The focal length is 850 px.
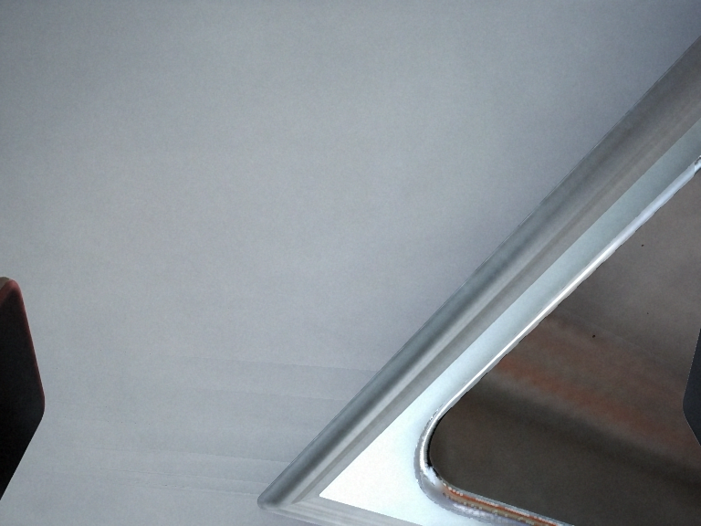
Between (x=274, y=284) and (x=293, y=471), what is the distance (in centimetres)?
9.2

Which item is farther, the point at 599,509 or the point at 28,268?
the point at 599,509

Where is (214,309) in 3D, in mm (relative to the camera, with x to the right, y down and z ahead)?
(-42, 14, 258)

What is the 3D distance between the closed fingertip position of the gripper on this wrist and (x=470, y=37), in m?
0.115

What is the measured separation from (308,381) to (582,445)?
0.717 ft

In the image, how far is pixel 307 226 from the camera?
244 millimetres

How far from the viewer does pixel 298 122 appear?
0.221 m

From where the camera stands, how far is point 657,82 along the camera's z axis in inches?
9.17

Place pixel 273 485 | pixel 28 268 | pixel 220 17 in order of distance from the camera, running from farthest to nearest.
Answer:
pixel 273 485 → pixel 28 268 → pixel 220 17

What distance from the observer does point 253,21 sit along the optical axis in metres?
0.202

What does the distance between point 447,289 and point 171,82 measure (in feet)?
0.364

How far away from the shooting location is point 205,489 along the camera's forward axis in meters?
0.313

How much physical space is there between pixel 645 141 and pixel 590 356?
0.248 m

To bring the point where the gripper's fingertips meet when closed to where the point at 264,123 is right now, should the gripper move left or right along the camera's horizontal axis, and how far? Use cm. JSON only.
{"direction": "left", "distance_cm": 2.4}

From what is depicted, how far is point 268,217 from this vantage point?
0.239 m

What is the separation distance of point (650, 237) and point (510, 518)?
0.526 feet

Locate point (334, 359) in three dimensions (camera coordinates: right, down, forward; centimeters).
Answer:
(-0.5, 3.2, 28.1)

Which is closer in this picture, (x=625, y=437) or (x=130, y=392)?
(x=130, y=392)

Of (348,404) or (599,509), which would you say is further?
(599,509)

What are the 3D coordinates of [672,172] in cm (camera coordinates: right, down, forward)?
(9.6, -2.7, 25.3)

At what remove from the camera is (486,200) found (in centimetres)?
24.9

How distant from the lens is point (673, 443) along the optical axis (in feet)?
1.666

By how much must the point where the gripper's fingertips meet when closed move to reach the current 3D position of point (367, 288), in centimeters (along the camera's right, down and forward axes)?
(0.3, 0.4, 14.2)

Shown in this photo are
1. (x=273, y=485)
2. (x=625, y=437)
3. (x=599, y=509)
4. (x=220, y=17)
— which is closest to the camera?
(x=220, y=17)

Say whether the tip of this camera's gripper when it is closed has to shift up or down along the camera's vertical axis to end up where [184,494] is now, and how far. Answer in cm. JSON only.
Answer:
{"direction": "down", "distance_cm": 8.2}

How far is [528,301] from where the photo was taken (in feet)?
0.910

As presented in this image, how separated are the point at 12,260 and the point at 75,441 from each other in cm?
7.9
